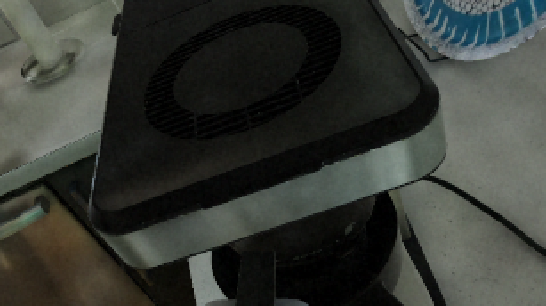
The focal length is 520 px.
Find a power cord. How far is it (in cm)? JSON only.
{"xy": [477, 203], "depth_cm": 53.0}
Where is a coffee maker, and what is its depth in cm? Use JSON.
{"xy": [310, 130], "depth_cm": 22.5}
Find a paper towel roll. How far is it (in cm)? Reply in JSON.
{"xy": [54, 59], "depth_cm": 122.2}
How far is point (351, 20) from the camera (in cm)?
27.5
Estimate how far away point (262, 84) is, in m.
0.261
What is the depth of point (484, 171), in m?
0.609
